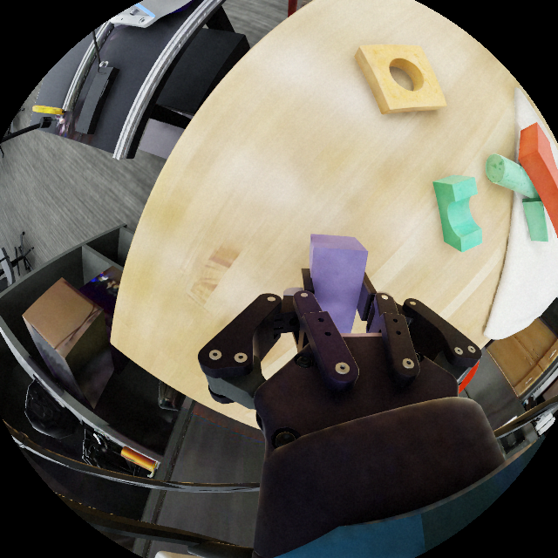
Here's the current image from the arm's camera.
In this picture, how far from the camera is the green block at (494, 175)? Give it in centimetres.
13.5 cm.
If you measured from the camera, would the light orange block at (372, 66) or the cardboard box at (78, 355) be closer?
The light orange block.
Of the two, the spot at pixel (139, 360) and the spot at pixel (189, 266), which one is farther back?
The spot at pixel (139, 360).
